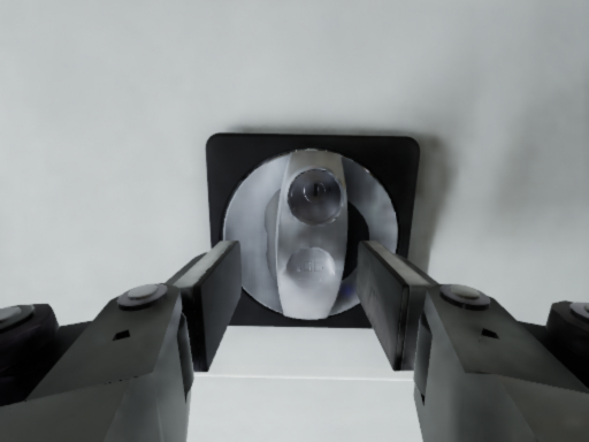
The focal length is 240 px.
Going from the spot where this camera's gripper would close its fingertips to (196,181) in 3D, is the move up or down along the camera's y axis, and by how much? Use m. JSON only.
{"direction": "up", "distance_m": 0.034}

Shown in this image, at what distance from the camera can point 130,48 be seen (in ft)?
0.304

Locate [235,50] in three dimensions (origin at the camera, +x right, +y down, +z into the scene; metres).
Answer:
(-0.023, -0.066, 0.092)

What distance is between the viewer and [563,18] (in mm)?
90

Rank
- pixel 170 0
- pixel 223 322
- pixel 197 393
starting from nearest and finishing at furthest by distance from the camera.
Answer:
1. pixel 223 322
2. pixel 170 0
3. pixel 197 393

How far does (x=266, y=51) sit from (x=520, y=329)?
109 mm

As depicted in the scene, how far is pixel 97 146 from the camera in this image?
0.328ft

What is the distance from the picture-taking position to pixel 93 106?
0.097m

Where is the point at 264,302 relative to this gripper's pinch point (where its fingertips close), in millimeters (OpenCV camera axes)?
(-16, 20, 17)

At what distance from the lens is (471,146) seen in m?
0.099

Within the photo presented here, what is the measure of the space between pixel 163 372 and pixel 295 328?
0.093 meters

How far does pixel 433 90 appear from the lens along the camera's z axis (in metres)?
0.095

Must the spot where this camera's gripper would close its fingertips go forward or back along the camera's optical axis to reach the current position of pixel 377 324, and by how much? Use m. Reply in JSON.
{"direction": "back", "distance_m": 0.024}

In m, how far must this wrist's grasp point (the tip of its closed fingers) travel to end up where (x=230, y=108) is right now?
0.068

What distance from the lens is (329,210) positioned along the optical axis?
8.9 cm

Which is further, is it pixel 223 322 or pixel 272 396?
pixel 272 396

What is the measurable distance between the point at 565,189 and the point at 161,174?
0.173 m

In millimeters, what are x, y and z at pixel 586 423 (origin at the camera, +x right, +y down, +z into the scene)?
(22, 15, 18)

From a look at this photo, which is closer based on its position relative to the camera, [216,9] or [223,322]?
[223,322]

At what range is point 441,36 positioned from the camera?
0.091 m

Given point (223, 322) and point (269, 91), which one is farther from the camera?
point (269, 91)

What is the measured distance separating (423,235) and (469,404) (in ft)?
0.296

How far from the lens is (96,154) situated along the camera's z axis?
0.331 feet

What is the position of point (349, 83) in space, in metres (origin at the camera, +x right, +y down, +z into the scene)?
(0.022, -0.054, 0.095)

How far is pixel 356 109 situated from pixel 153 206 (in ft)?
0.313

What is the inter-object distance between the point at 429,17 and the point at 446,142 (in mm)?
46

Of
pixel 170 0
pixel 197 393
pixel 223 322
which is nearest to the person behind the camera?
pixel 223 322
